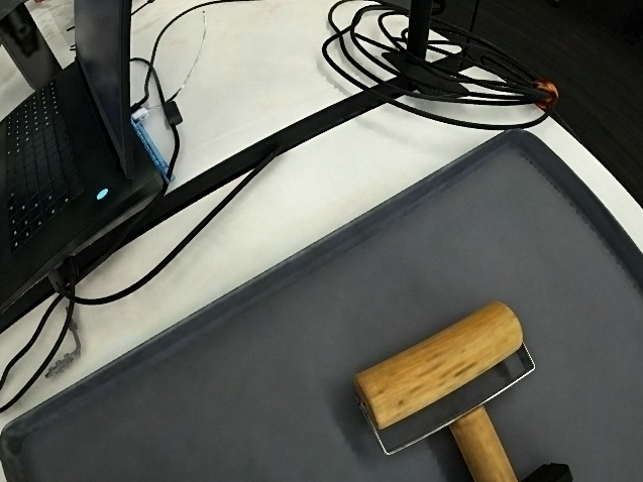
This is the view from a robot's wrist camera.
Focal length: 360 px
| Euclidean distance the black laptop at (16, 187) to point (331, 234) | 38.1 centimeters |
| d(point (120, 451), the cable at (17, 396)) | 12.8 centimeters |
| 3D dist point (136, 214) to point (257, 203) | 11.9 centimeters |
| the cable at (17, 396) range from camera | 22.4 centimeters |
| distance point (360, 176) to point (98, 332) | 28.6 centimeters |
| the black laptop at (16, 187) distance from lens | 31.5 centimeters |
